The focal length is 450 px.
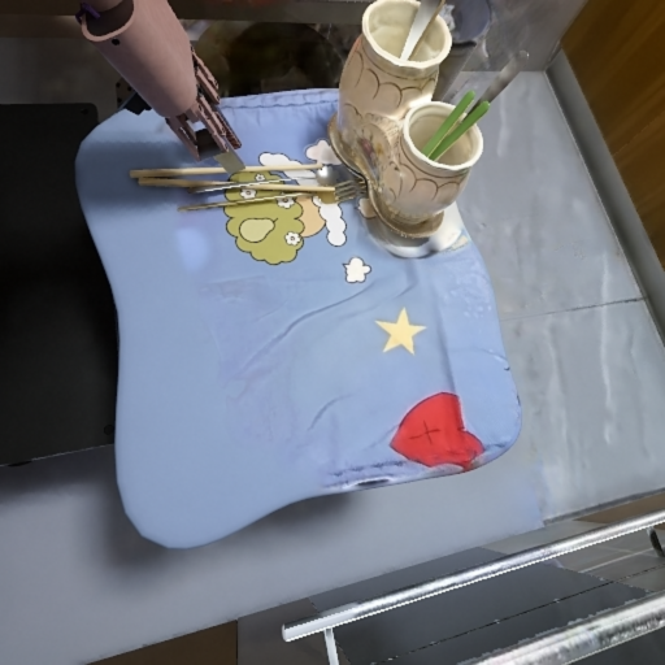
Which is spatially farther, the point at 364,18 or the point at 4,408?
the point at 4,408

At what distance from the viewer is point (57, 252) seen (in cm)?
66.2

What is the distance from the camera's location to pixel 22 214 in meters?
0.671

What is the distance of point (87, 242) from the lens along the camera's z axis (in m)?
0.676

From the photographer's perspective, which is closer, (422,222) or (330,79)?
(422,222)

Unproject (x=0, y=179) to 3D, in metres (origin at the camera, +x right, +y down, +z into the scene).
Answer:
(-0.500, -0.230, 0.682)

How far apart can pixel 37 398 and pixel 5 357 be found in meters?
0.071

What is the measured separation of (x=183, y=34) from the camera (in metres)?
0.375

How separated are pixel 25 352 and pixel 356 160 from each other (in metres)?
0.502

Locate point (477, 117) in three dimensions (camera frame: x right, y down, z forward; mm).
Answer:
(137, -203, 428)

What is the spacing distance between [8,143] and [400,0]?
631mm

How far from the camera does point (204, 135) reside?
0.430m

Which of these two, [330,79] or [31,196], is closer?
[31,196]

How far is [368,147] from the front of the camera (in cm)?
48.4

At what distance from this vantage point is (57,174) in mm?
703

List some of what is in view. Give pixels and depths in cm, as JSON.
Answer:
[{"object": "cream double utensil holder", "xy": [392, 140], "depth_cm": 45.3}, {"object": "green tulip spoon", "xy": [464, 105], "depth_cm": 43.0}, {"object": "gold fork", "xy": [321, 195], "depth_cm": 53.1}, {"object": "wooden chopstick", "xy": [140, 175], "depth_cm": 49.2}]

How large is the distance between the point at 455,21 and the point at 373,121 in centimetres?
92.6

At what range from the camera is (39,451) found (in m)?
0.573
